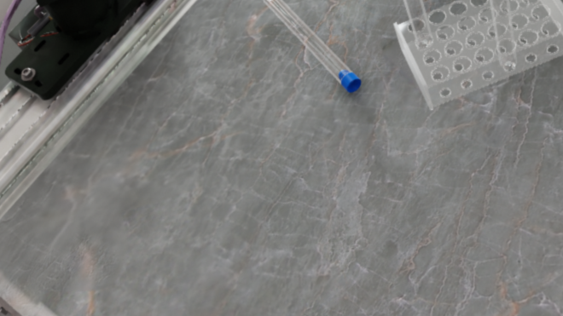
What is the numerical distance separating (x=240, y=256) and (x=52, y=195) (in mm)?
209

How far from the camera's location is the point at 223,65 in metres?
0.811

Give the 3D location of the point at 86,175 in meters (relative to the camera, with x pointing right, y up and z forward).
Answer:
(-0.182, -0.017, 0.791)

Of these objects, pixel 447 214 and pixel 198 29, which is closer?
pixel 447 214

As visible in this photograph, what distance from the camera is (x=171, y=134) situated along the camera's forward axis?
786mm

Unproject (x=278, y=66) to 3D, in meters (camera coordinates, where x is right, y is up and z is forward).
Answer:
(-0.003, 0.085, 0.789)

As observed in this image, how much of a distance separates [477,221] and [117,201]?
31.9cm

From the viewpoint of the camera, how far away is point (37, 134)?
0.838 metres

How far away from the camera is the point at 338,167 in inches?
28.01

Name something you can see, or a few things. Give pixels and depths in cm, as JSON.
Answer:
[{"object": "clear test tube rack", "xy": [425, 71], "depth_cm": 69.3}]

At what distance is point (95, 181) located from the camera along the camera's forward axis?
784mm

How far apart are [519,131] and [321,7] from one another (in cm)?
23.8

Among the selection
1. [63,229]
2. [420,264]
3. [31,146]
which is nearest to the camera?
[420,264]

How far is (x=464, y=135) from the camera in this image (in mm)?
690

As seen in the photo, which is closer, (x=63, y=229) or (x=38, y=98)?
(x=63, y=229)

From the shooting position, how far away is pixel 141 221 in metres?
0.745

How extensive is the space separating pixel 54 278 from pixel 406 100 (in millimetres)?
342

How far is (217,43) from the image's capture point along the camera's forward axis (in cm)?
82.8
